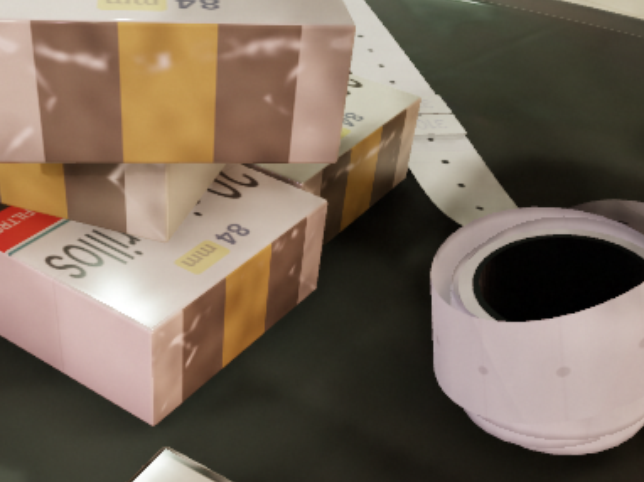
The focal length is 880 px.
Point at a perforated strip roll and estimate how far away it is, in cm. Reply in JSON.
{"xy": [568, 361], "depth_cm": 13.7}
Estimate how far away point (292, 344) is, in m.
0.18
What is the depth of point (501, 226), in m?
0.17
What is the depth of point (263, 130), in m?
0.14
